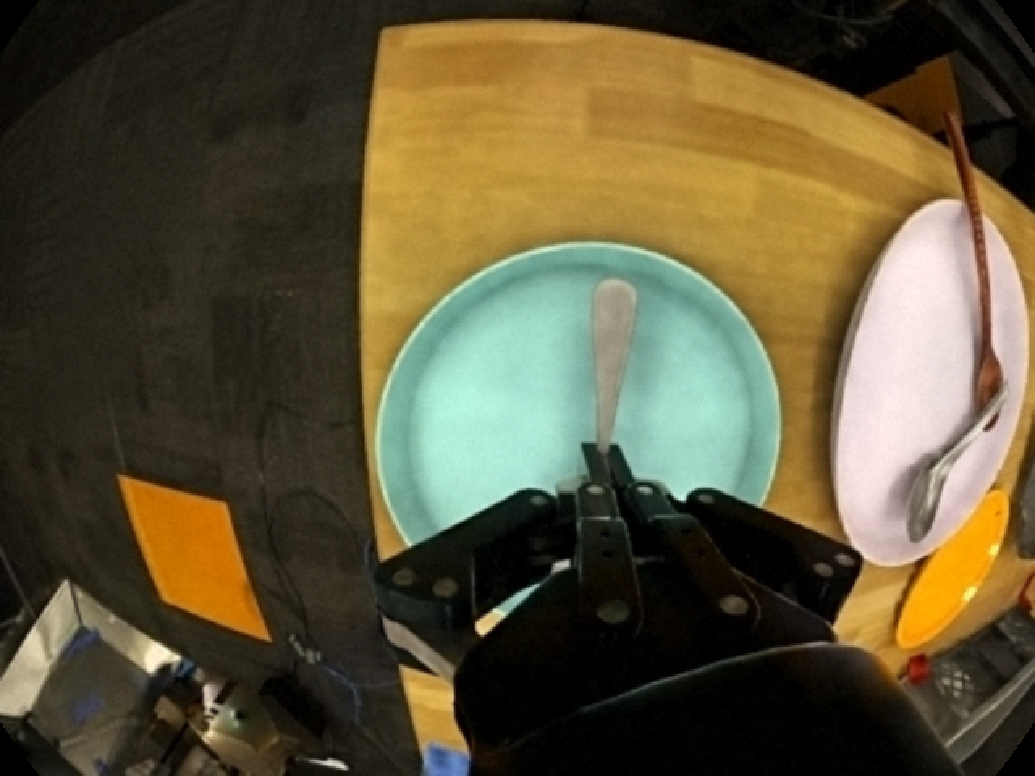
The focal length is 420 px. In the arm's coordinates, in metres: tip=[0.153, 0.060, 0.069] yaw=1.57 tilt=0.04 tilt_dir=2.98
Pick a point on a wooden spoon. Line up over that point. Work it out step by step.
Wooden spoon: at (984, 392)
Spot straight below the gripper: (588, 445)
Offset right in the image: about 0.316 m
Offset up in the image: about 0.037 m
Image right, in the arm's axes = (cos(yaw), sin(yaw)) = (cos(1.57), sin(1.57)) = (0.001, 1.000)
Image up, in the arm's axes = (-sin(yaw), cos(yaw)) = (-1.000, 0.001)
Move = offset right * image right + offset up * image up = 0.316 * (0.001, 1.000) + 0.037 * (-1.000, 0.001) = (-0.037, 0.316) m
Goal = tip + move = (0.153, 0.060) + (-0.037, 0.316) = (0.116, 0.376) m
Length of the move = sqrt((-0.037)^2 + 0.316^2) = 0.318 m
Lined up before the move (within 0.02 m)? 0.318 >= 0.02, so no
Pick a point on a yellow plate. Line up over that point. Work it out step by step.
Yellow plate: at (946, 587)
Spot straight below the gripper: (588, 445)
Offset right in the image: about 0.389 m
Offset up in the image: about -0.157 m
Image right, in the arm's axes = (cos(yaw), sin(yaw)) = (cos(1.57), sin(1.57)) = (0.001, 1.000)
Image up, in the arm's axes = (-sin(yaw), cos(yaw)) = (-1.000, 0.001)
Move = offset right * image right + offset up * image up = 0.389 * (0.001, 1.000) + (-0.157) * (-1.000, 0.001) = (0.157, 0.389) m
Goal = tip + move = (0.153, 0.060) + (0.157, 0.389) = (0.310, 0.449) m
Length of the move = sqrt(0.157^2 + 0.389^2) = 0.419 m
Lined up before the move (within 0.02 m)? 0.419 >= 0.02, so no
